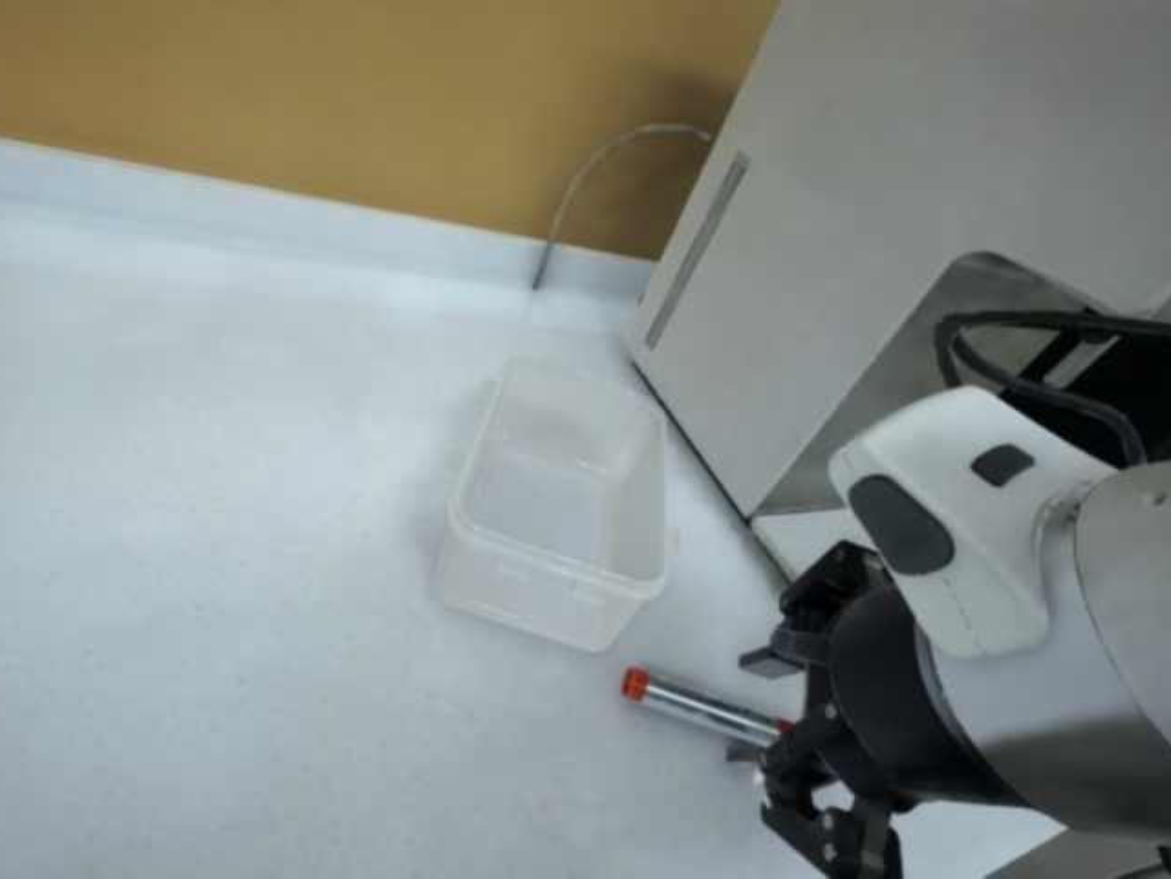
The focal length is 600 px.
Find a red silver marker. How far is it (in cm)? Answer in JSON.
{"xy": [681, 698], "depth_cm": 32.8}
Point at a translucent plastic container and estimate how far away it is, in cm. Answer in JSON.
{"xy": [601, 541], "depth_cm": 41.4}
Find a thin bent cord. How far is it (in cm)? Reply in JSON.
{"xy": [579, 178], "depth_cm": 57.7}
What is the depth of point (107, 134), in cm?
47.6
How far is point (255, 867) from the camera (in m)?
0.229
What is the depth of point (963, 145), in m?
0.329
